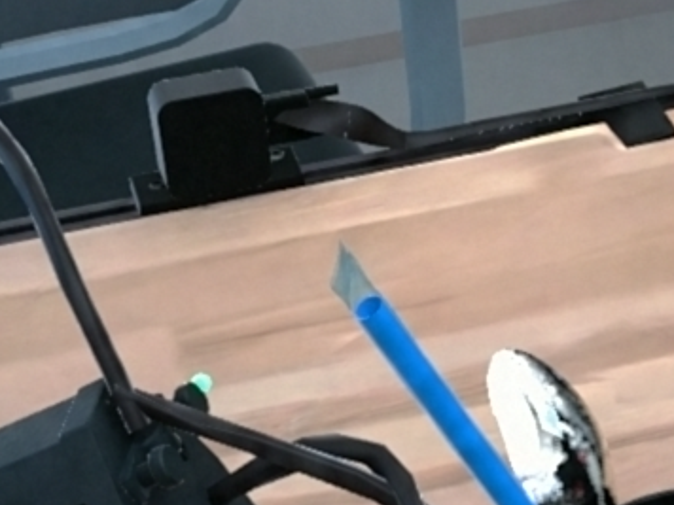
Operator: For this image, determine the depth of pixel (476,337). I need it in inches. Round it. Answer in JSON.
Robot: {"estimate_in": 39}
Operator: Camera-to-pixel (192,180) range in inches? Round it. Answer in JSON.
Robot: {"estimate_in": 43}
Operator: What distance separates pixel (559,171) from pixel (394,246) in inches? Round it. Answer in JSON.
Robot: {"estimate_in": 4}
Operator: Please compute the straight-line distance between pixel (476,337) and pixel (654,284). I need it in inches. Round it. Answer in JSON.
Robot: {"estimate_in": 3}
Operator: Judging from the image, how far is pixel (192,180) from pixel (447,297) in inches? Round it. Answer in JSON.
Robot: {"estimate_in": 5}
